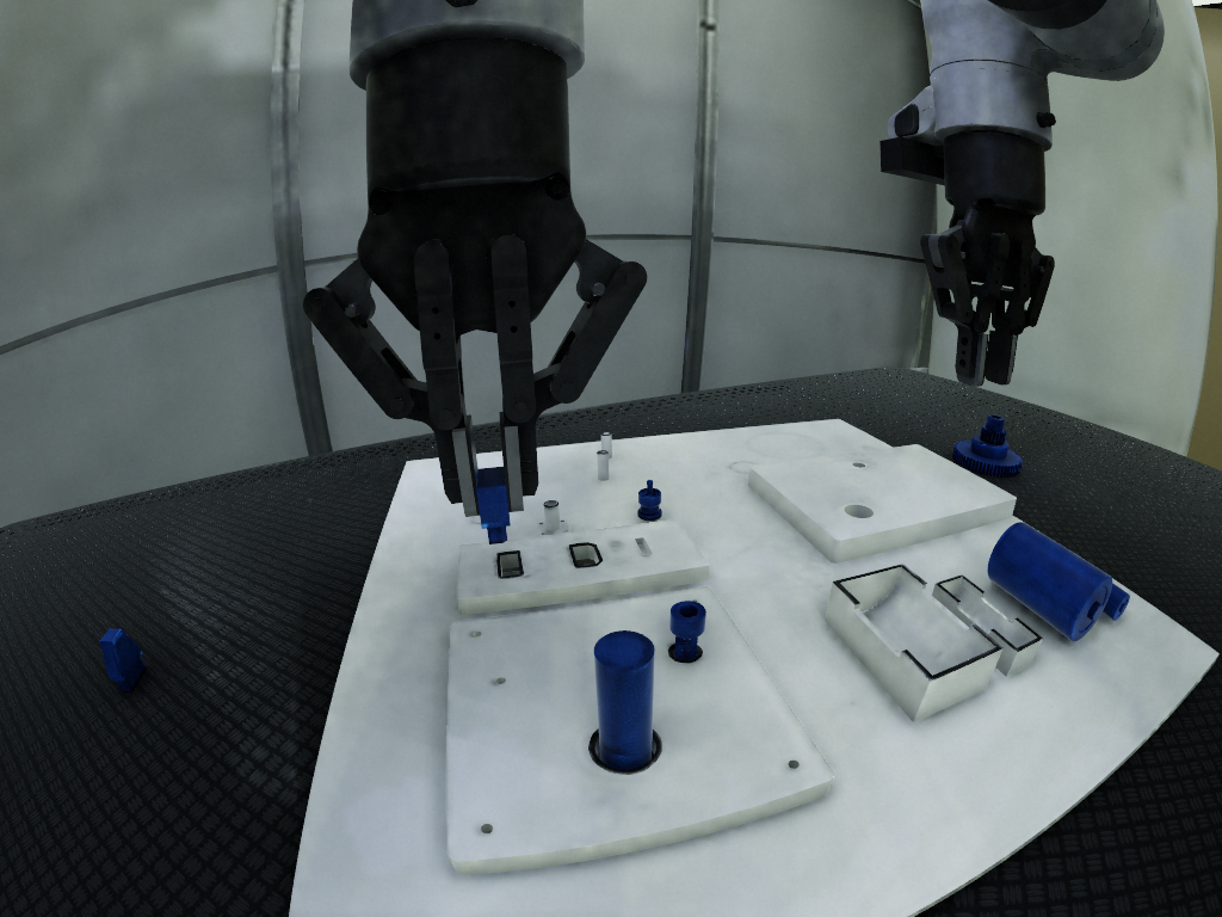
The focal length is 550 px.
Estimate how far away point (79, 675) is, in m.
0.165
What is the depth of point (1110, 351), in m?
0.932
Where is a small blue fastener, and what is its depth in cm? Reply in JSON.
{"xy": [687, 613], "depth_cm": 19.1}
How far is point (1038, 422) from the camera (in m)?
0.492
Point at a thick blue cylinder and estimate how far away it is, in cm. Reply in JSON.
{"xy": [1071, 603], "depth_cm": 16.9}
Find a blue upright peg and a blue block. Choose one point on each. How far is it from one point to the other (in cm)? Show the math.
Blue upright peg: at (617, 678), depth ≈ 13.1 cm
Blue block: at (500, 514), depth ≈ 21.6 cm
Difference in the image plane ≈ 5.7 cm
Depth difference = 21.6 - 13.1 = 8.5 cm
Straight-line distance = sqrt(difference in the image plane^2 + depth difference^2) = sqrt(5.7^2 + 8.5^2) = 10.2 cm
